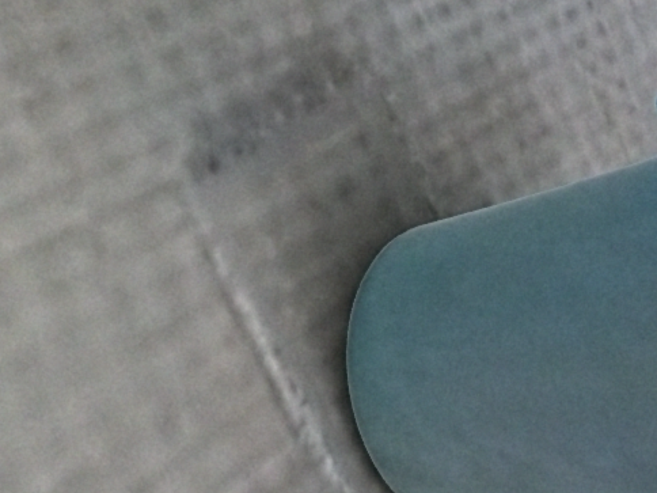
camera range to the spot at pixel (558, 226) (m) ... 0.247
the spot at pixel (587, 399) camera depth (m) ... 0.233
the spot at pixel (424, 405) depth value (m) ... 0.260
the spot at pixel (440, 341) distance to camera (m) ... 0.257
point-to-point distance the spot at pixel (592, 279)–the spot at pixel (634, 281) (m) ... 0.009
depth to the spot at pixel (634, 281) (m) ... 0.226
